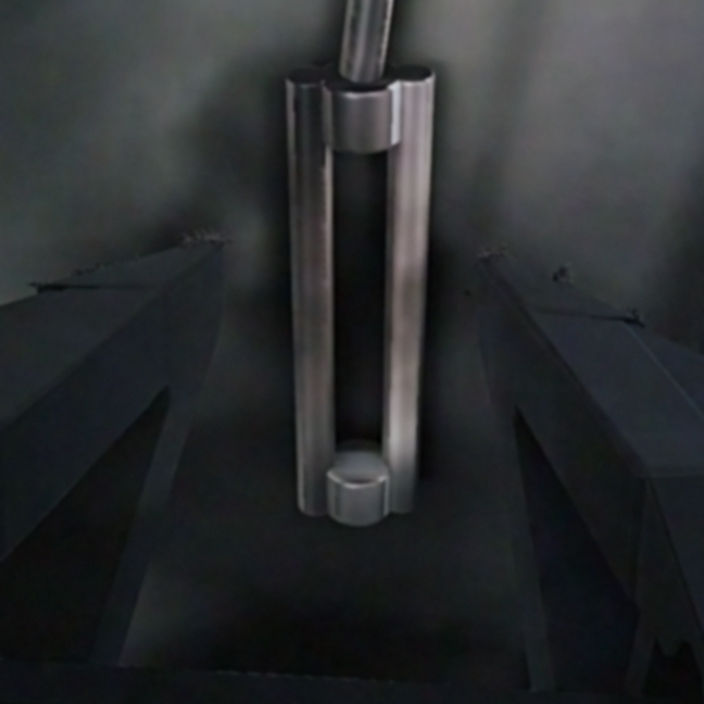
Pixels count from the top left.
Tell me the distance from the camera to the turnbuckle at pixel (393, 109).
15.5 centimeters, roughly.
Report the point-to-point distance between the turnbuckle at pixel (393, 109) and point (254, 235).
Close to 3.1 centimeters.
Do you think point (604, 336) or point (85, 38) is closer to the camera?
Point (604, 336), it seems.
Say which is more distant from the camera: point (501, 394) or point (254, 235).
Point (254, 235) is deeper.
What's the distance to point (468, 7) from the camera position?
15.6 centimeters or so.
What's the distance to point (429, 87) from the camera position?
Approximately 15.5 centimeters.
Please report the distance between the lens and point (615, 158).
Roughly 16.7 centimeters from the viewpoint.
